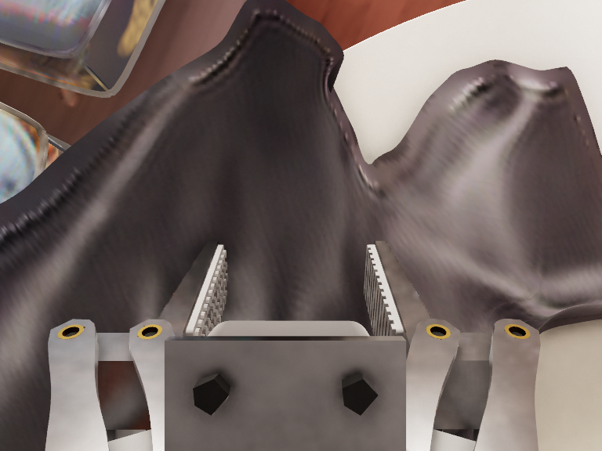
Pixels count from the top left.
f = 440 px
**camera to the spot at (585, 158) longer than camera to the spot at (415, 353)?**
yes

**what is distance of the spot at (559, 189) to the camera**
about 20.6 cm

**depth of the spot at (351, 232)**
about 19.5 cm

**Is the spot at (364, 247) more distant from the camera than 10 cm?**
yes

**Checking: how far is the spot at (482, 387) from my camera right now?**
about 11.4 cm

